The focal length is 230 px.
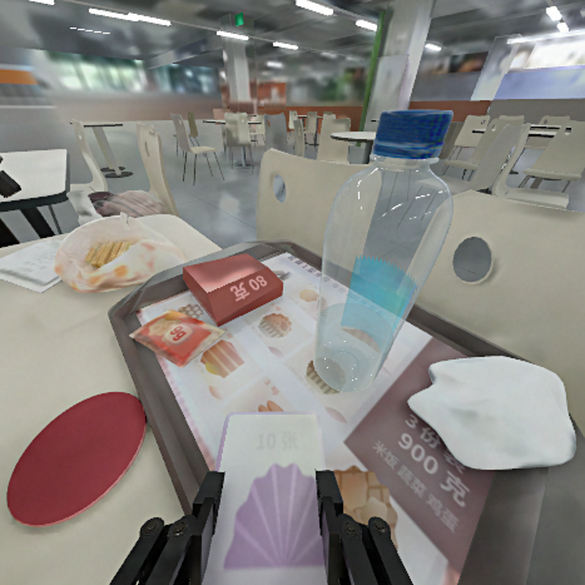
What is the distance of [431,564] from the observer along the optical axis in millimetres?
135

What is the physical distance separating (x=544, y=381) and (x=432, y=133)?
0.212 metres

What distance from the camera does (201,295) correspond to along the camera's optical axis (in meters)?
0.278

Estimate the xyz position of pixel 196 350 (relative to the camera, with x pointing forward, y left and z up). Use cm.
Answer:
(24.1, 10.6, -6.2)

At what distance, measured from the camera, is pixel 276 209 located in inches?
25.43

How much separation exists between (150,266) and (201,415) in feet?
0.780

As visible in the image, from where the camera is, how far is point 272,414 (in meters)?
0.125

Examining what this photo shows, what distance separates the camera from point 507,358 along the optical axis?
0.685 ft

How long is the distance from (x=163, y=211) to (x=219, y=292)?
1135 mm

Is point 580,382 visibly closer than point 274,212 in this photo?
Yes

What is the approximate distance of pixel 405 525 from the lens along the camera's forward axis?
5.80 inches

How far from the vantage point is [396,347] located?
257 millimetres

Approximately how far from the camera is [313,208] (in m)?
0.567

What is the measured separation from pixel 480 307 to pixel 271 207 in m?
0.531

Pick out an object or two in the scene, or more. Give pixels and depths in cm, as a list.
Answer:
- red round coaster (107,430): 18.3 cm
- white tissue (464,400): 18.5 cm
- small red packet (177,332): 25.2 cm
- clear water bottle (390,198): 10.8 cm
- white paper (40,254): 40.0 cm
- red box (228,287): 27.9 cm

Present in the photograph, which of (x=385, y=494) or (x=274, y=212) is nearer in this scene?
(x=385, y=494)

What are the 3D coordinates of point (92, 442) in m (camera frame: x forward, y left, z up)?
(0.175, 0.163, -0.121)
